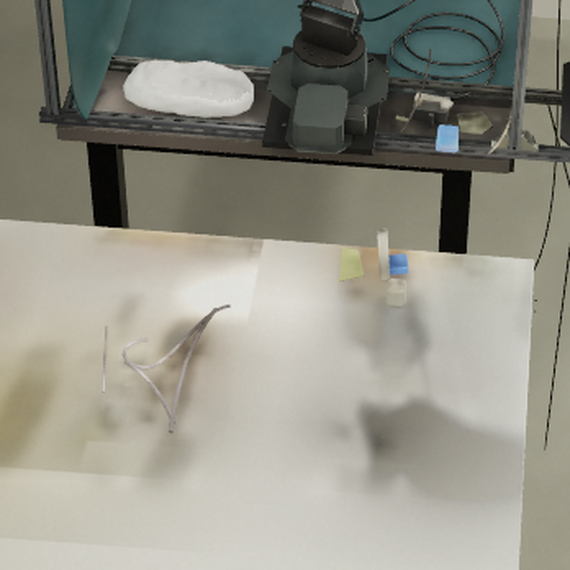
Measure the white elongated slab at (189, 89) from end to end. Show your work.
True size ≈ 22.0 cm
Edge pixels: (123, 89), (253, 89)
Apparent size = 253 - 123 = 130 px
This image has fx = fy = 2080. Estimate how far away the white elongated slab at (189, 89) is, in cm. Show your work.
Depth = focal length * true size / apparent size = 2080 * 22.0 / 130 = 352.0 cm
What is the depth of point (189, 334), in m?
3.144
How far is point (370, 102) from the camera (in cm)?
353.5
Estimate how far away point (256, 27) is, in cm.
372.7
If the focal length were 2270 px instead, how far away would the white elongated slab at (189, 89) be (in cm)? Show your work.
Depth = focal length * true size / apparent size = 2270 * 22.0 / 130 = 384.2 cm
